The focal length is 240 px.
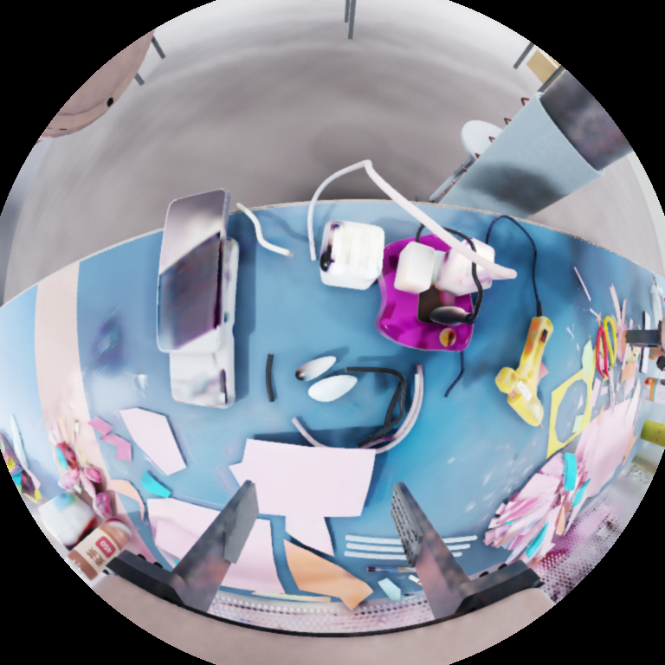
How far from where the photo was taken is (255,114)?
944 millimetres

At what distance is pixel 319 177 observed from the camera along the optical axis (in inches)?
37.55

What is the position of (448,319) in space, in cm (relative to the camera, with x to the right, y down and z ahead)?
(8.6, -0.9, 16.6)

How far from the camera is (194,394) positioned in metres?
0.202

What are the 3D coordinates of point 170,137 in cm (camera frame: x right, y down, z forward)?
(-103.1, -124.0, 93.4)

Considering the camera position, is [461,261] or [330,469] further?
[330,469]

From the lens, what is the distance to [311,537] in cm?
21.8

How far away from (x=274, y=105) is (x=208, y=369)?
61.72 inches

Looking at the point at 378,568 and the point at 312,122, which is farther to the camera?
the point at 312,122

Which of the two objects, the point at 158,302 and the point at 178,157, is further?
the point at 178,157

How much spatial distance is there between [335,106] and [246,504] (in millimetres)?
1612

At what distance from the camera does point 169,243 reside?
19.0 centimetres

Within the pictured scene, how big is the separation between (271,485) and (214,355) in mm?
147

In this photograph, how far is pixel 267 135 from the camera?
94.7 cm

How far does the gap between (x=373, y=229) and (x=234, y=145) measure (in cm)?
132.2

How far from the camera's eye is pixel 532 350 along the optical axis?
0.677 feet

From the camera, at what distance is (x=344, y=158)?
0.955 m
